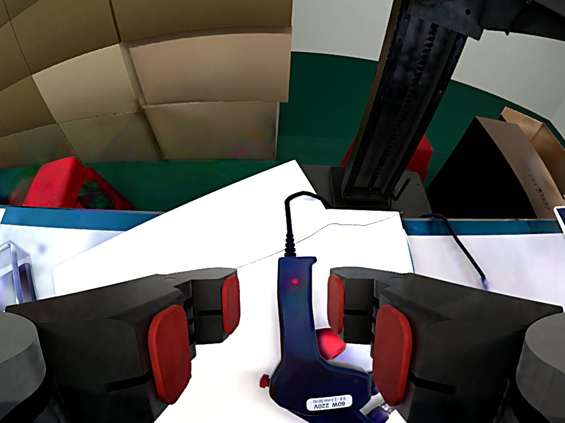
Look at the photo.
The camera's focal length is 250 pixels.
I need to know if the spot at pixel 329,199 is closer than 0.38 m to the camera. (yes/no)
=> no
Does the dark blue soldering gun at 314,385 lie farther from the camera than the red plastic stool at 66,185? (yes/no)
=> no
The clear plastic box at 26,281 is less than 0.13 m from camera, true? (yes/no)
=> no
